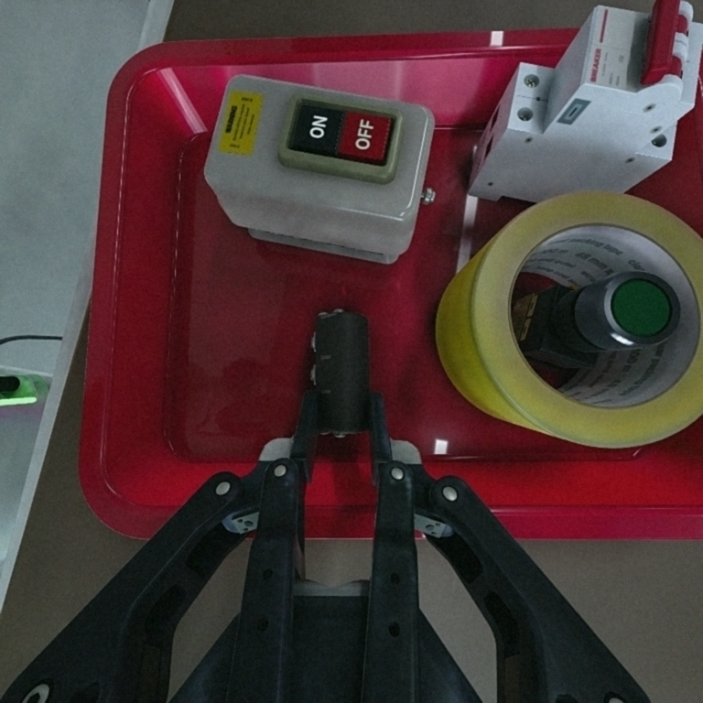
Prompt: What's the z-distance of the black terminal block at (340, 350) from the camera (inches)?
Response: I'd estimate 5.0 inches.

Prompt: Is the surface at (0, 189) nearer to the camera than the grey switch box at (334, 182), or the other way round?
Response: The grey switch box at (334, 182) is closest.

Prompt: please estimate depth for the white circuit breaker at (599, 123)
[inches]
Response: Around 4.4 inches.

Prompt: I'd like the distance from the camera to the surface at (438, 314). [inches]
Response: Close to 6.2 inches.

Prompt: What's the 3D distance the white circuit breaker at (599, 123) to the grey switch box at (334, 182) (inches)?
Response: Approximately 4.6 inches.

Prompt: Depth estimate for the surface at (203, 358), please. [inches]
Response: Somewhere near 6.4 inches.

